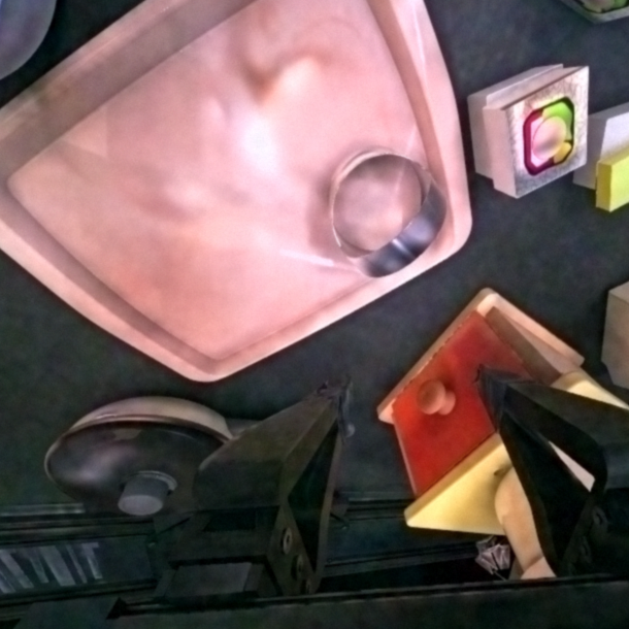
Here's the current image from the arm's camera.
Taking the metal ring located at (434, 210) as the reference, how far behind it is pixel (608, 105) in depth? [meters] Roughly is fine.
0.03m

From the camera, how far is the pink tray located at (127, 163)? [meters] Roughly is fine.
0.19m

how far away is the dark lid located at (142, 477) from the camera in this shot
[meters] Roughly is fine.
0.24m

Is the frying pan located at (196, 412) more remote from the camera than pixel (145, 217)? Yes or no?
yes

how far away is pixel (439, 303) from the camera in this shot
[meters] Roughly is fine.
0.22m

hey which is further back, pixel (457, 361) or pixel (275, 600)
pixel (457, 361)

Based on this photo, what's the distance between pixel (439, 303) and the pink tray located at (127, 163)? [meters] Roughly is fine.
0.19m

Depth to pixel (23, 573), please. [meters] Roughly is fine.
0.39m

